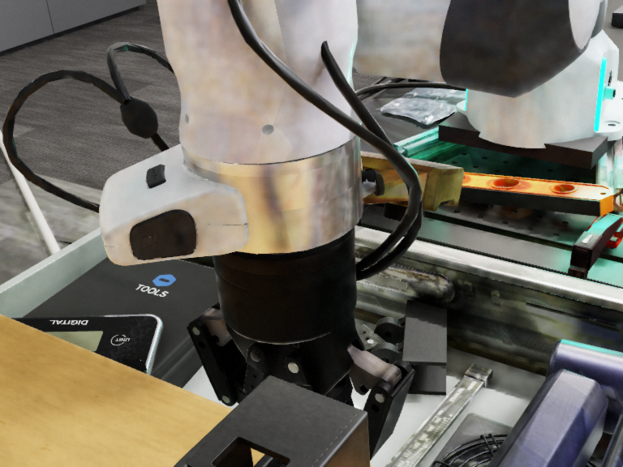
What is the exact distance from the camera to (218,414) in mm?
356

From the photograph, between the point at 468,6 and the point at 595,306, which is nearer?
the point at 468,6

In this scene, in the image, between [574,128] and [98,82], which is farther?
[574,128]

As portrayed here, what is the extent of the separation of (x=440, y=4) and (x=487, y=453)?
302mm

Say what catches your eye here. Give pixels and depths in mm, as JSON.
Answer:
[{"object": "caliper", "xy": [471, 387], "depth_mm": 578}, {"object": "orange bar", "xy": [482, 183], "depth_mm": 797}]

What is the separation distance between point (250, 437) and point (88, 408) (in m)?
0.121

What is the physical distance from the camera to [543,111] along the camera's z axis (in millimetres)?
806

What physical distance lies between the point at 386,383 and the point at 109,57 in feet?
0.806

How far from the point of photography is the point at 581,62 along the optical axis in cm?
78.9

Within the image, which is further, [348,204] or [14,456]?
[348,204]

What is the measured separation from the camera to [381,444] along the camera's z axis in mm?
441

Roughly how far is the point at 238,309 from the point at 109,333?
0.239 metres

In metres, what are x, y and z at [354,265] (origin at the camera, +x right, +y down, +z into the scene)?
(0.022, 0.017, 0.414)

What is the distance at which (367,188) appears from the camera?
405 millimetres

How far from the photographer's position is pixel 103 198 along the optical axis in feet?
1.283

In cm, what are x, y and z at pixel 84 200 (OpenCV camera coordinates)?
(-14.5, -2.1, 51.2)

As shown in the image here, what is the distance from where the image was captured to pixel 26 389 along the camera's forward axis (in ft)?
1.251

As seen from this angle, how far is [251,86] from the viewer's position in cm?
33.4
